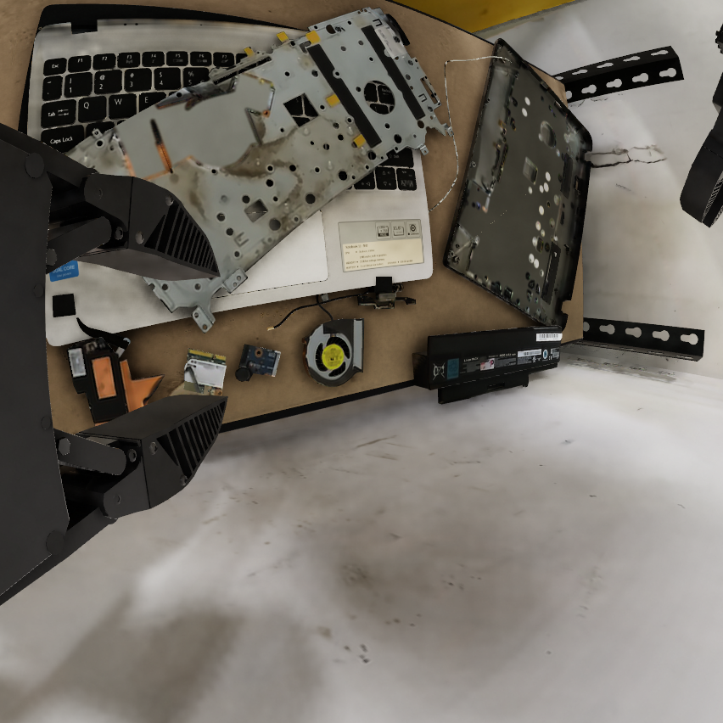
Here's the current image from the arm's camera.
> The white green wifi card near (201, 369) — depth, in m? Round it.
Roughly 0.26 metres.
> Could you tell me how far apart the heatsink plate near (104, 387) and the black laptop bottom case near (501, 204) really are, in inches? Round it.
I get 15 inches.
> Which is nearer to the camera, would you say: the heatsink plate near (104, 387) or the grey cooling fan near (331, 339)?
The heatsink plate sits closer.
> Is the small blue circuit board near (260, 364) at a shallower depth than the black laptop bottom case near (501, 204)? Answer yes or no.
Yes
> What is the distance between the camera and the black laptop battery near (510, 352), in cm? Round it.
40 centimetres, roughly.
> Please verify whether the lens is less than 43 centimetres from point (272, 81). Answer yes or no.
Yes
